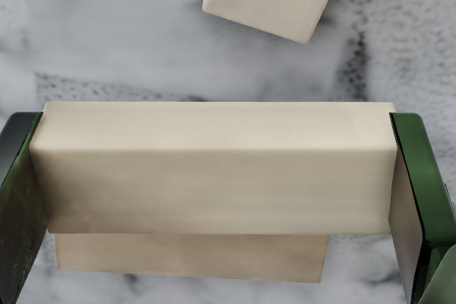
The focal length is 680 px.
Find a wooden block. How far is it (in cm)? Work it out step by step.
Position in the image: (258, 175)
Endpoints: (34, 167), (393, 168)
Size in pixels = √((393 − 34)² + (168 − 167)²) = 359 px
True size ≈ 7.2 cm
Depth = focal length × true size ÷ size in pixels = 680 × 7.2 ÷ 359 = 13.6 cm
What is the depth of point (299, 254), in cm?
18.7
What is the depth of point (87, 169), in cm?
13.6
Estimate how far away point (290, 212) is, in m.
0.142
